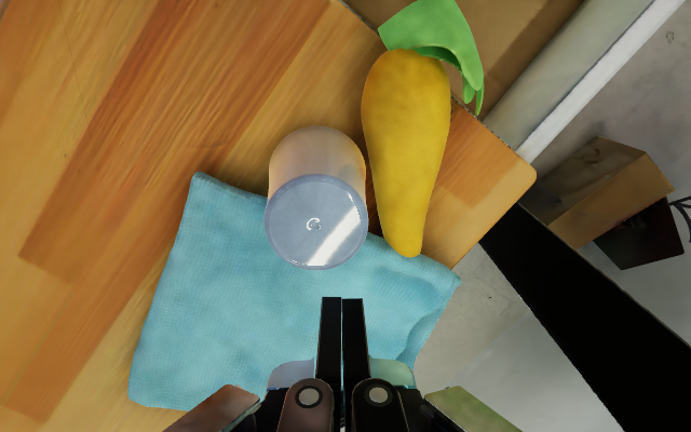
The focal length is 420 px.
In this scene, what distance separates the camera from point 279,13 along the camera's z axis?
18.7cm

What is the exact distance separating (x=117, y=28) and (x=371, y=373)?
0.589 ft

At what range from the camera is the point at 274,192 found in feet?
0.499

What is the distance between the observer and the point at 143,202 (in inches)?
8.56

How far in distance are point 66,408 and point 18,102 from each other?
18.9 cm

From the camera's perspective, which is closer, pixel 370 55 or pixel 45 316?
pixel 370 55

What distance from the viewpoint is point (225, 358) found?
0.243 m

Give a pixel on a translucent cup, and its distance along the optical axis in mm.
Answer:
(317, 164), 160 mm

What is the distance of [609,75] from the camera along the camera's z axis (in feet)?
0.714

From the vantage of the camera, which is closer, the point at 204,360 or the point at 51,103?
the point at 51,103

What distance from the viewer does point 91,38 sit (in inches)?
7.37

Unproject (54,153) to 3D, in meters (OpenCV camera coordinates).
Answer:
(-0.141, -0.030, 0.206)

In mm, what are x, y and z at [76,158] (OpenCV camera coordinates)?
(-132, -28, 207)

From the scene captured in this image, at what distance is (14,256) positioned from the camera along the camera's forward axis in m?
0.225

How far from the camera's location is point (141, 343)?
0.240 meters

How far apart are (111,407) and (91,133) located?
0.175 m

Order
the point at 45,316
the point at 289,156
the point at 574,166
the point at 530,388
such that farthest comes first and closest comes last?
the point at 530,388, the point at 574,166, the point at 45,316, the point at 289,156

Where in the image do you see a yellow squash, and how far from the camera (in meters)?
[417,149], 0.176 meters

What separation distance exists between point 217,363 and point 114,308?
66 mm
